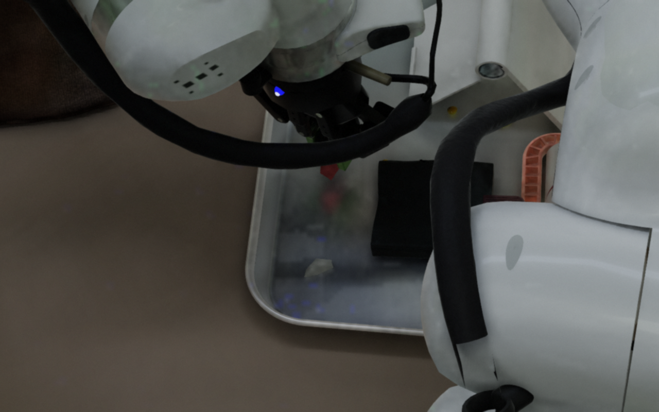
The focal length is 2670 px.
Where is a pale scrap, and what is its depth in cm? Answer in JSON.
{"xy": [312, 269], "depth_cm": 202.7}
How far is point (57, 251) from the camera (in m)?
2.040
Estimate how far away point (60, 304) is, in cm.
201.5
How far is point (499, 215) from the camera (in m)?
1.376
